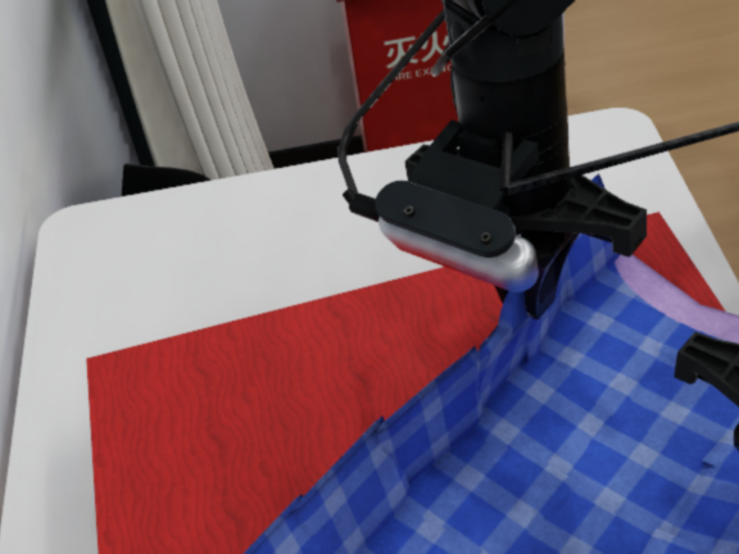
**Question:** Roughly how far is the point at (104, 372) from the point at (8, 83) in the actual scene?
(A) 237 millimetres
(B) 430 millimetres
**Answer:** (B) 430 millimetres

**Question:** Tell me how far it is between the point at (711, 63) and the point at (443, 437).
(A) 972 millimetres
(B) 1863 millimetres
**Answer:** (B) 1863 millimetres

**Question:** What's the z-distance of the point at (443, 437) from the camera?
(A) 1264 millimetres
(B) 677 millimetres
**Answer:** (B) 677 millimetres

